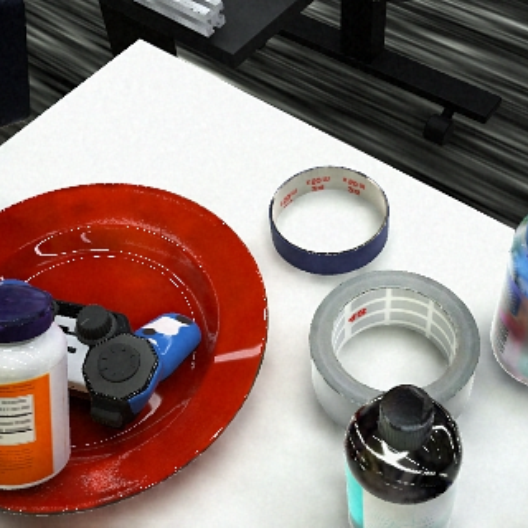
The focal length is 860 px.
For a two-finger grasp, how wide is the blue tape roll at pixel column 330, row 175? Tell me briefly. Maybe 3.4 inches.
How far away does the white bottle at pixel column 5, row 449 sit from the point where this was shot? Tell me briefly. Depth: 19.4 inches.
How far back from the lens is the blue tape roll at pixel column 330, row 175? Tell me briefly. About 25.7 inches.
